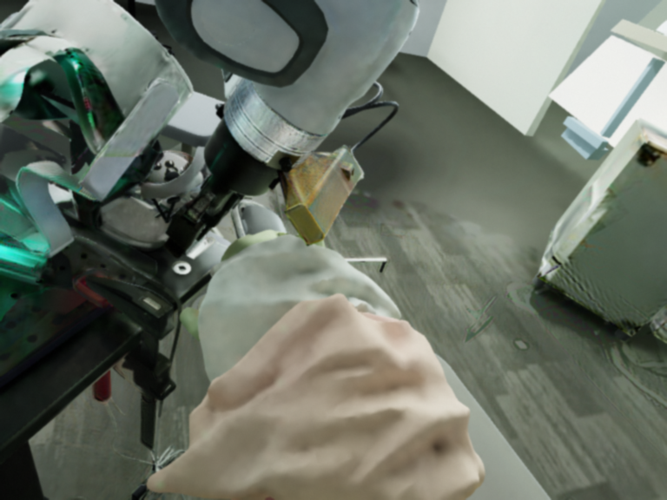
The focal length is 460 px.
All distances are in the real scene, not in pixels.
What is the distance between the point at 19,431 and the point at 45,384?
42mm

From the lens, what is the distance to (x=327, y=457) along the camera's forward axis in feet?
0.919

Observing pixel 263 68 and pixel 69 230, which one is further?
pixel 69 230

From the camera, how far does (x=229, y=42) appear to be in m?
0.297

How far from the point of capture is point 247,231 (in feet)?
1.621

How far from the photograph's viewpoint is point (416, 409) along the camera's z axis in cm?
29.7

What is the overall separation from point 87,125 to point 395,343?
1.004 ft

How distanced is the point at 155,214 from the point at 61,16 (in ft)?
0.762

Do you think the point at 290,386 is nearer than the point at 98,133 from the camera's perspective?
Yes

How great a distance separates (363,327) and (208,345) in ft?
0.479

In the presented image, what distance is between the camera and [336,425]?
0.936 ft

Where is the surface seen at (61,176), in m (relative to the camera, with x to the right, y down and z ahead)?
(-0.251, -0.068, 0.423)

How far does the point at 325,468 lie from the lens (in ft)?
0.909

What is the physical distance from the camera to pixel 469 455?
324mm

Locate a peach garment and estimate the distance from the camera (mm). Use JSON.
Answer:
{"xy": [376, 411], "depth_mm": 291}

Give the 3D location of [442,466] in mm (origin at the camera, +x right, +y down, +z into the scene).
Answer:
(72, 144, 304)

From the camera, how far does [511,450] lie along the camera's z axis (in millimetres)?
939

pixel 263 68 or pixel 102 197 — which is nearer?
pixel 263 68
